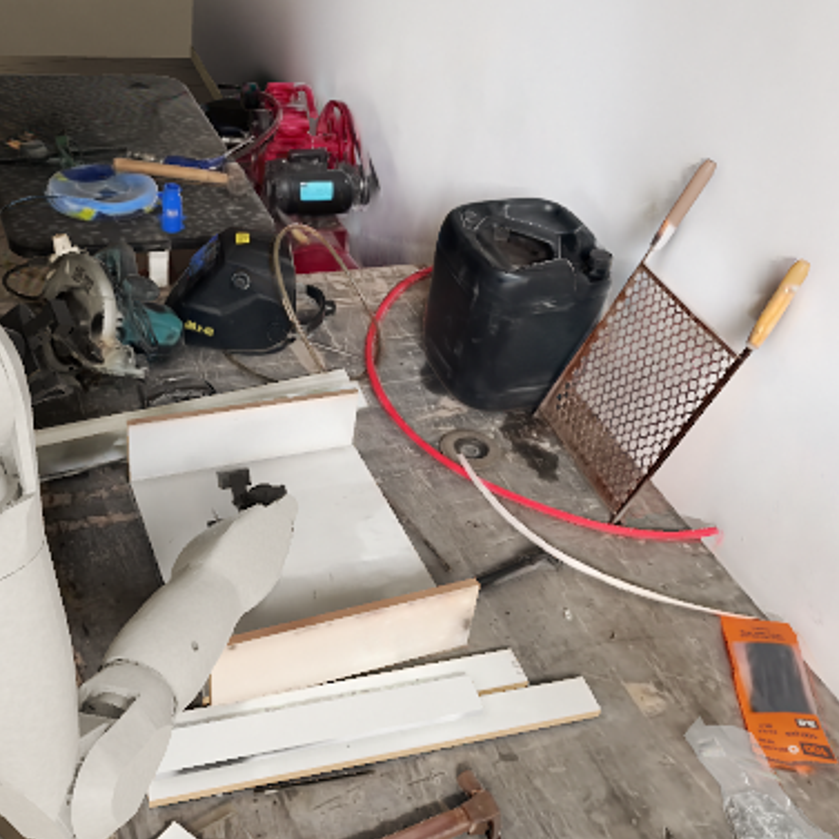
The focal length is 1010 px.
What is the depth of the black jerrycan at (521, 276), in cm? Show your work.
Real size: about 44.1 cm
Edges: (499, 411), (535, 198)
Size in pixels = sqrt((535 - 499)^2 + (411 - 198)^2) = 216 px
Distance from the camera = focal length * real size / size in pixels = 1010 * 44.1 / 216 = 206.2 cm
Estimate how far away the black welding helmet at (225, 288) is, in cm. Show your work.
Real size: about 22.8 cm
Edges: (214, 236), (238, 349)
Size in pixels = sqrt((238 - 214)^2 + (349 - 236)^2) = 116 px
Distance from the camera = focal length * real size / size in pixels = 1010 * 22.8 / 116 = 198.5 cm
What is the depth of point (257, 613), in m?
1.528
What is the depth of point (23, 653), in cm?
78.2
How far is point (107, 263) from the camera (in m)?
1.939
